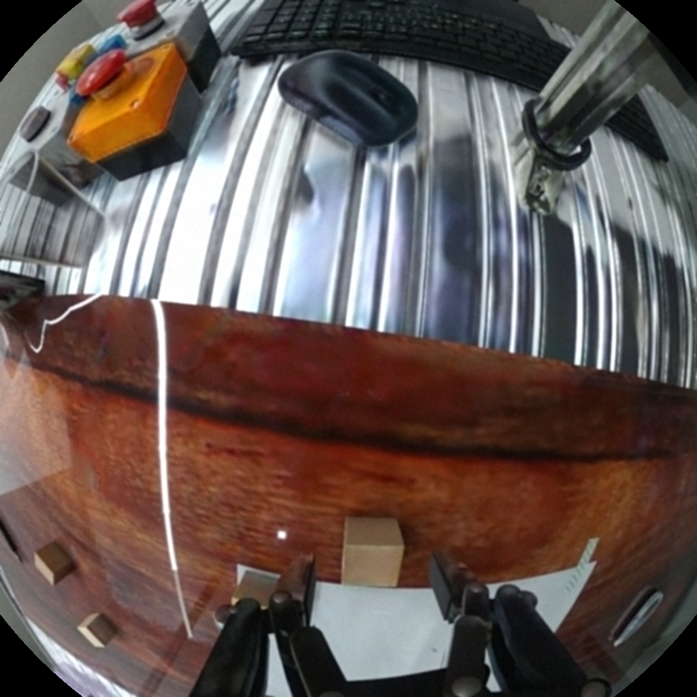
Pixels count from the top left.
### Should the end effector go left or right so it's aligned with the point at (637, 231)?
Relative to my fingers, the point at (637, 231) is on my right.

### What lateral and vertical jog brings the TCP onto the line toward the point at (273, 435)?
The in-plane displacement between the gripper axis and the point at (273, 435) amounts to 53 mm left and 63 mm up.

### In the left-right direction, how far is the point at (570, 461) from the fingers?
Compared with the fingertips, the point at (570, 461) sits off to the side by 138 mm right.

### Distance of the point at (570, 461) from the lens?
The range from the camera to the point at (570, 461) is 156 mm.

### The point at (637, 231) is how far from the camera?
In this image, the depth of the point at (637, 231) is roughly 162 mm.

